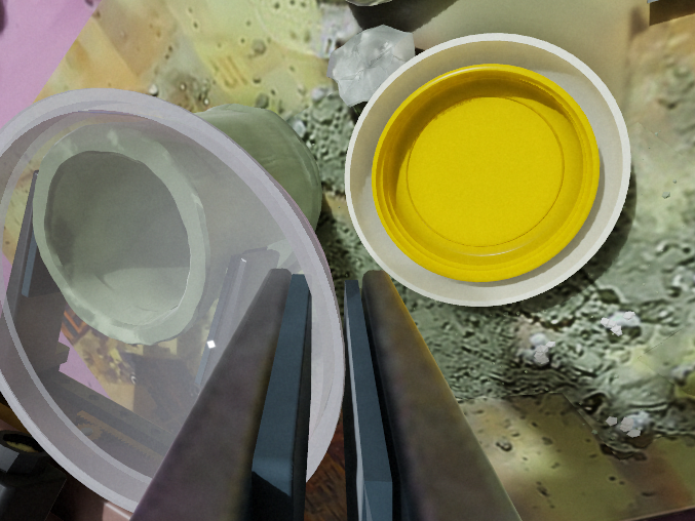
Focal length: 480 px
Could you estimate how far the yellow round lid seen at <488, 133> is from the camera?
16.3 centimeters.
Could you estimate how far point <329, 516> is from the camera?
24.9 centimeters.
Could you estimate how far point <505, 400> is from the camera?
20.0 centimeters.
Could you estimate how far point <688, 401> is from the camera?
17.8 centimeters.
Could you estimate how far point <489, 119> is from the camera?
16.1 centimeters.
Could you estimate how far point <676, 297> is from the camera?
16.9 centimeters.
